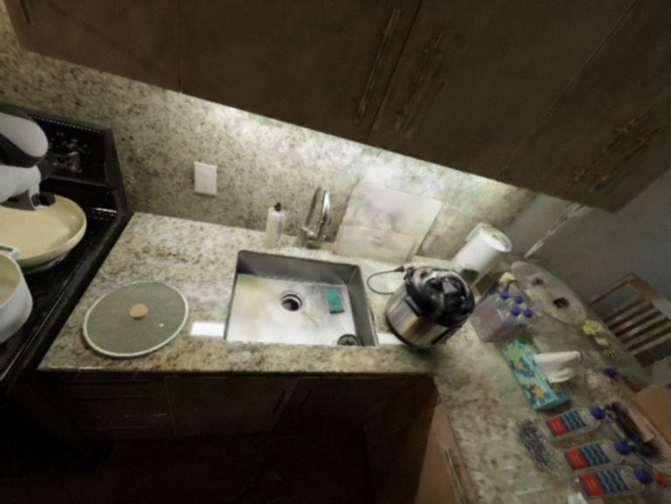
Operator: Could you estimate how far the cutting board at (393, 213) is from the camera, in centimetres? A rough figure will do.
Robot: 121 centimeters
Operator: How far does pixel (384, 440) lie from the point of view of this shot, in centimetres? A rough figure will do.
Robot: 127 centimeters
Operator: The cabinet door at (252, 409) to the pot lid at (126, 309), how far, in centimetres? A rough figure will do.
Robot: 60 centimeters
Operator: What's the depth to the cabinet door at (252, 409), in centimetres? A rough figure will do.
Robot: 109 centimeters
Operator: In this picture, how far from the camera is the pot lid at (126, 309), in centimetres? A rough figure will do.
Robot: 80 centimeters
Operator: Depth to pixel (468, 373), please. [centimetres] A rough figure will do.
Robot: 103 centimeters
